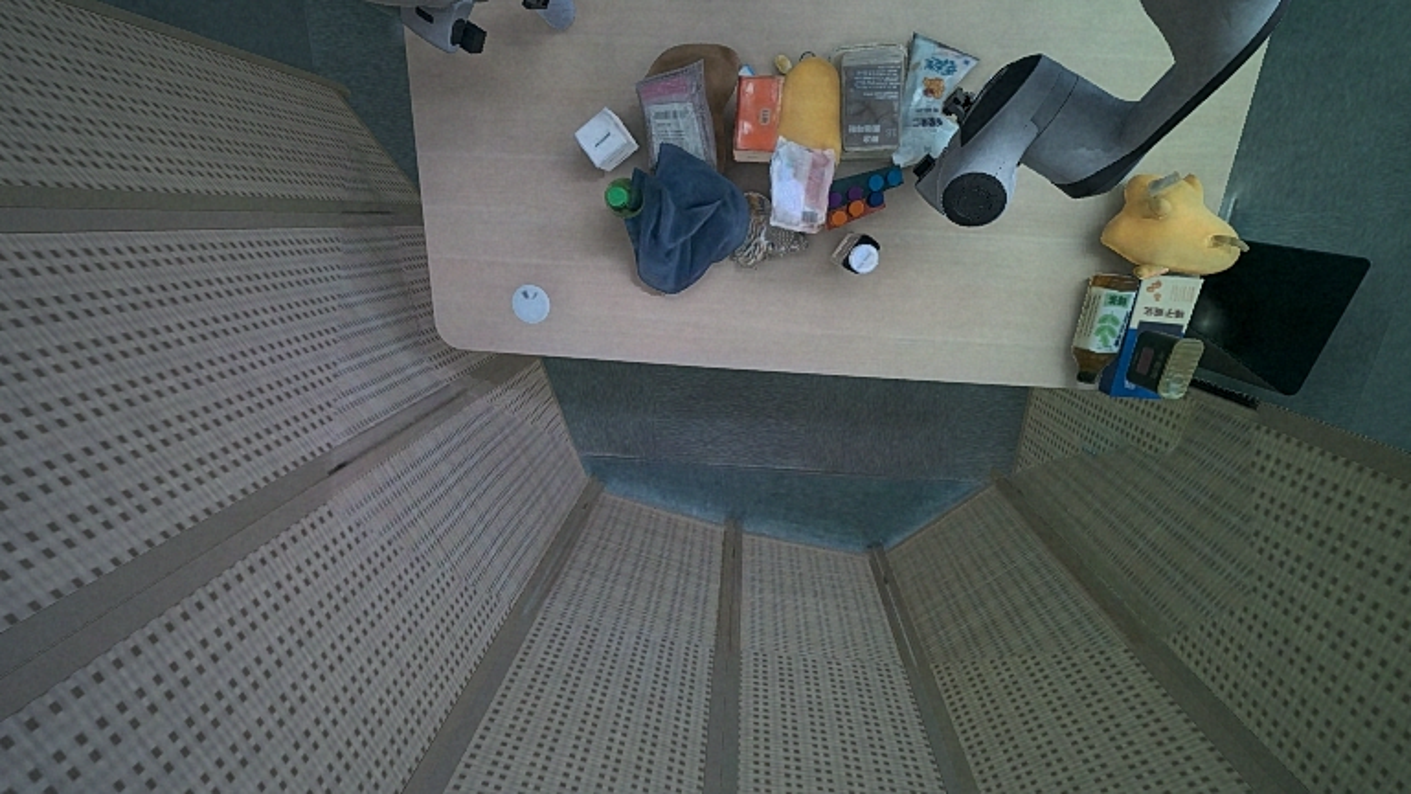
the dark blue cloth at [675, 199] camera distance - 35 in.
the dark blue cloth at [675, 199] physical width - 8 in.
